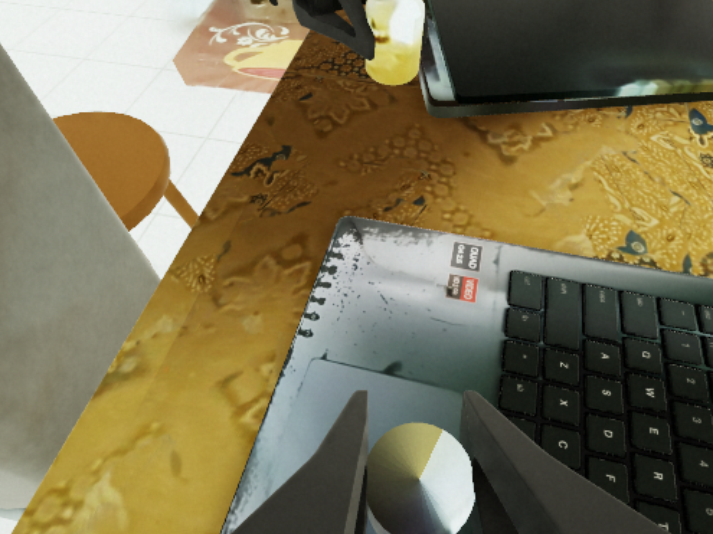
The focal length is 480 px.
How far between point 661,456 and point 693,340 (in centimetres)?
6.1

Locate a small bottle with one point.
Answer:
(398, 43)

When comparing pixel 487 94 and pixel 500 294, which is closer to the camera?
pixel 500 294

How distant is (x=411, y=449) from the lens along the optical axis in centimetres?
10.6

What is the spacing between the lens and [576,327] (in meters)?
0.229

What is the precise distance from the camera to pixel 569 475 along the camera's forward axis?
72mm

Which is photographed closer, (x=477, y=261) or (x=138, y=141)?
(x=477, y=261)

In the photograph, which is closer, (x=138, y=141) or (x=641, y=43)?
(x=641, y=43)

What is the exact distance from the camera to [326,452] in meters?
0.080

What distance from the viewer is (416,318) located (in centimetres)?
23.8

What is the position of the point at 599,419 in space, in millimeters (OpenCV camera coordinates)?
(105, 65, 204)

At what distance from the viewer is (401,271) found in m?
0.255

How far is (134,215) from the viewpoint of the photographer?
699 millimetres

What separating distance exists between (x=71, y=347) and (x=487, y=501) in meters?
0.250

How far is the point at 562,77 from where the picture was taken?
0.329 meters

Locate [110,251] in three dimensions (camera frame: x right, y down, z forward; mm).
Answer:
(-157, -11, 314)

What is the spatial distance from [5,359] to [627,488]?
10.61 inches

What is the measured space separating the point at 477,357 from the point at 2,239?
22.3cm
